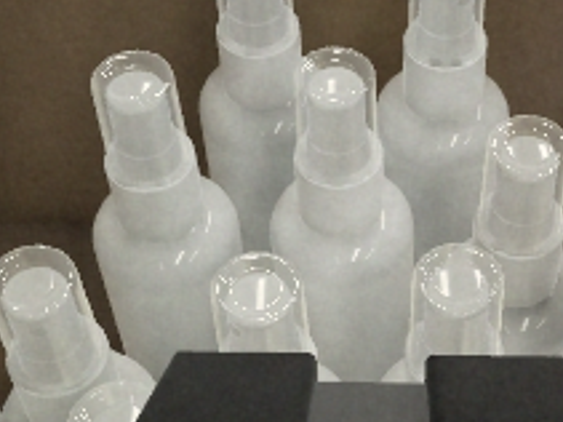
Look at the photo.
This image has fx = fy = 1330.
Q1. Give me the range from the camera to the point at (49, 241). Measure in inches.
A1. 19.2 inches

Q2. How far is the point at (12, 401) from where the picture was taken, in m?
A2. 0.327 meters

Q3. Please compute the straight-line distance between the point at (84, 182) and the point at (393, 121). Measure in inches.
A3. 5.6 inches

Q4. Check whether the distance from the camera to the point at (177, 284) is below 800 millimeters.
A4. Yes

